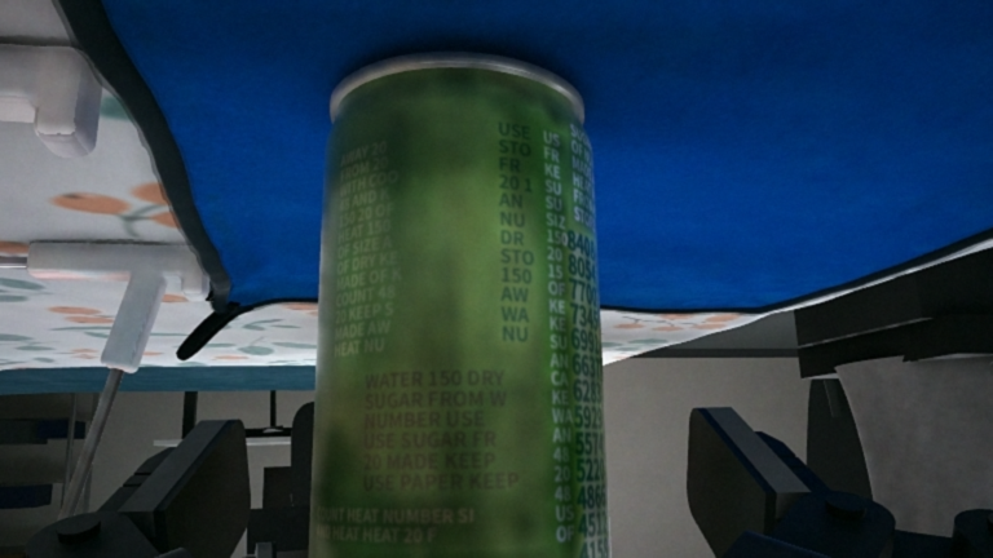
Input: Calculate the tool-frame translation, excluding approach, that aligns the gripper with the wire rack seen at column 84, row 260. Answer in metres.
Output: Move 0.140 m left and 0.016 m up.
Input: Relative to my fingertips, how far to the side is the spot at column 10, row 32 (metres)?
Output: Close to 0.085 m left.
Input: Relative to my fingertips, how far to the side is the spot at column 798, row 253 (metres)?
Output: Close to 0.131 m right.
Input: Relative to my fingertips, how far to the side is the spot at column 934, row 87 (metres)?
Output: Close to 0.101 m right.
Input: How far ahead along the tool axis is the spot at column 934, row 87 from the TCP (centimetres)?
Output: Around 2.3 cm forward.
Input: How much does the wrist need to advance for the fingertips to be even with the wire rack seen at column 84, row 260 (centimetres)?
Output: Something like 13.3 cm.
